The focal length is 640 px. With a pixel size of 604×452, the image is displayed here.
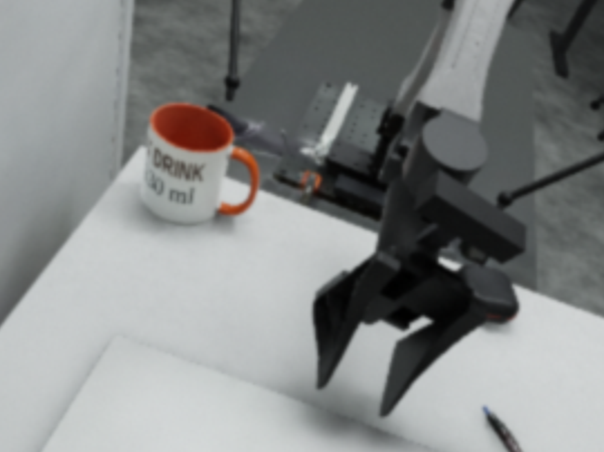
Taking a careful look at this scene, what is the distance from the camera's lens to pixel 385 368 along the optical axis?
2.043 ft

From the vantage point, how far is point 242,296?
645 millimetres

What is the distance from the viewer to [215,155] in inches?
25.68

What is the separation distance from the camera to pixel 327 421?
0.53 meters

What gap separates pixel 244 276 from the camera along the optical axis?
0.67 metres

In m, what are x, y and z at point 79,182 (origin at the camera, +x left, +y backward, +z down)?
(0.277, -0.836, -0.048)

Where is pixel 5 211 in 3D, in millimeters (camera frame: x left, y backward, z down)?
(290, -655, -9)

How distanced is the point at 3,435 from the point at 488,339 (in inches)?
19.25

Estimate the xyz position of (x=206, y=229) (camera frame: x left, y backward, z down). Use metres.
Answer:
(0.101, -0.706, 0.008)

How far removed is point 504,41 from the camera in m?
1.82

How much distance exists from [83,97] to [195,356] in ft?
1.18

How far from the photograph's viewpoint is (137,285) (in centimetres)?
61.9

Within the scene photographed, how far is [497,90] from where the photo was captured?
1558 mm

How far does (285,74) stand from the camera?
1.31 meters
